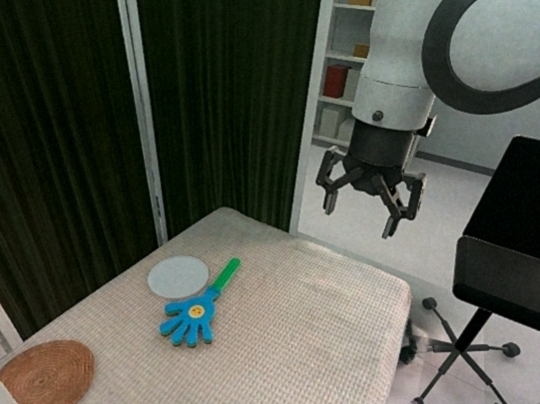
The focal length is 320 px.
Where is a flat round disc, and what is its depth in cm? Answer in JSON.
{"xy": [164, 282], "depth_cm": 77.0}
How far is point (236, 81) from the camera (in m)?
0.944
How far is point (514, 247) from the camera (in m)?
1.385
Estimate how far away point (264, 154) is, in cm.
113.3
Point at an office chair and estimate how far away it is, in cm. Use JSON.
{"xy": [498, 273], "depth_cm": 125.0}
